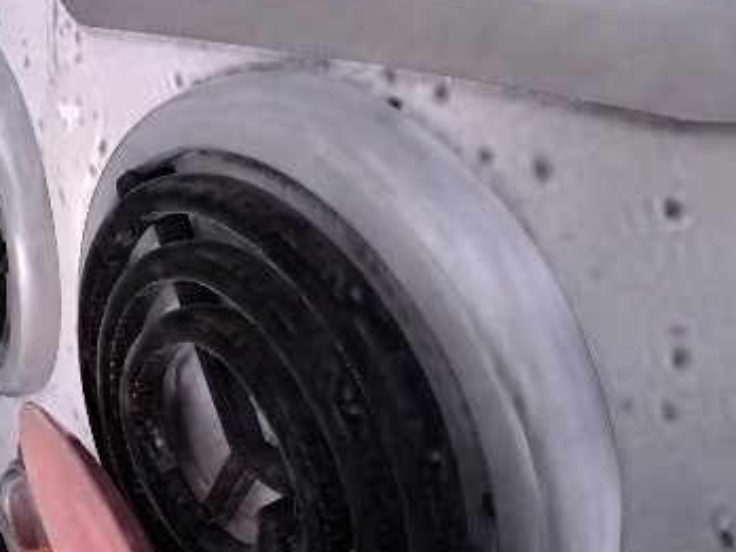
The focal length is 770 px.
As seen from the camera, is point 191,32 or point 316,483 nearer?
point 316,483

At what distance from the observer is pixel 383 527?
0.10 meters

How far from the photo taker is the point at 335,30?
4.23 inches

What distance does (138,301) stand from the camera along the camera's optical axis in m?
0.14

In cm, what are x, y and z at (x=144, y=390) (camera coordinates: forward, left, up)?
(14.7, 4.4, -2.3)

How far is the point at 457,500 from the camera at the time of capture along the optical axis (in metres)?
0.10

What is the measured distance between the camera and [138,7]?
142mm

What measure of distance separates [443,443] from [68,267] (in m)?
0.14

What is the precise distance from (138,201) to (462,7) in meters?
0.07

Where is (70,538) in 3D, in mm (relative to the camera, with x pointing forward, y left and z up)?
(198, 81, -77)

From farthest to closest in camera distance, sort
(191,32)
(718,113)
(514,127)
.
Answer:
(191,32), (514,127), (718,113)

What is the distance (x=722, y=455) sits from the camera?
8.5 cm

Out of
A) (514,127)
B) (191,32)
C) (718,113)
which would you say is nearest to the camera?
(718,113)

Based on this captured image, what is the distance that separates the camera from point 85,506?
0.18 meters

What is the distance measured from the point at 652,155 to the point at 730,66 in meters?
0.01

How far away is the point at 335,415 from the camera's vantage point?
104 mm

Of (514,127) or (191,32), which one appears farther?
(191,32)

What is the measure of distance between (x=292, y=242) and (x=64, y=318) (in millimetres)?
133

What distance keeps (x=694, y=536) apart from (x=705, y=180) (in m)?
0.04

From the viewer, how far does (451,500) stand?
3.82 inches

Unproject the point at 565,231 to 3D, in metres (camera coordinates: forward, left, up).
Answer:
(0.093, -0.025, 0.005)

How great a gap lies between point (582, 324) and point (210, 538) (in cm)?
8.8
